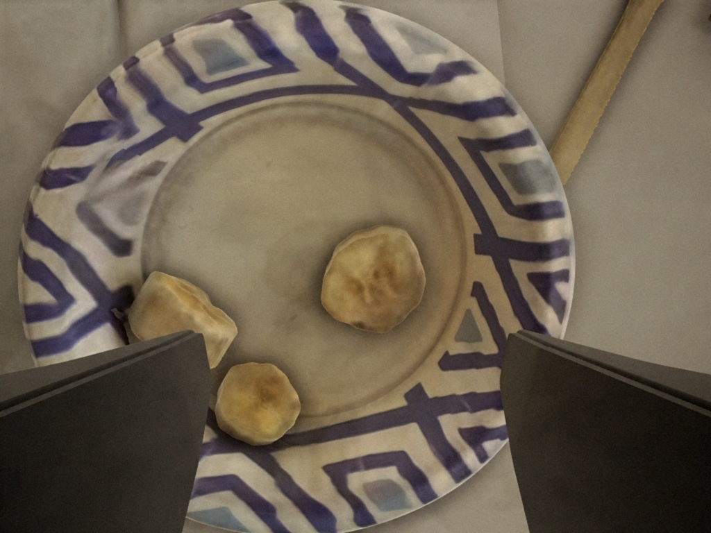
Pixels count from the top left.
is the camera less than 10 cm away from point <636, 142>
Reply YES or NO. -> NO
is the camera less than 30 cm away from point <366, 422>
Reply YES or NO. -> YES
is the camera less than 10 cm away from point <371, 377>
Reply YES or NO. -> NO
